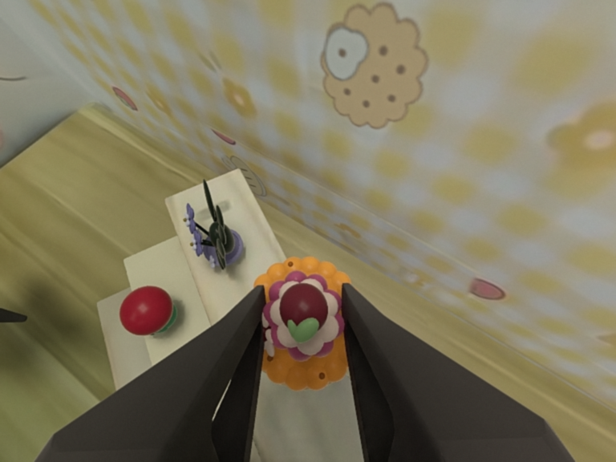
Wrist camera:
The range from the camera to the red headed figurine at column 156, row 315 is 0.194 m.
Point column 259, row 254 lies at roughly 0.199 m from the camera.
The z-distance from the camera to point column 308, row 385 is 0.111 m.
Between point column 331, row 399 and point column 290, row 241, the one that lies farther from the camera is point column 290, row 241.
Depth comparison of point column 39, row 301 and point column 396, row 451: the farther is point column 39, row 301.
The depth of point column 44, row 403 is 0.302 m.
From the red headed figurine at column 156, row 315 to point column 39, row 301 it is 0.280 m.
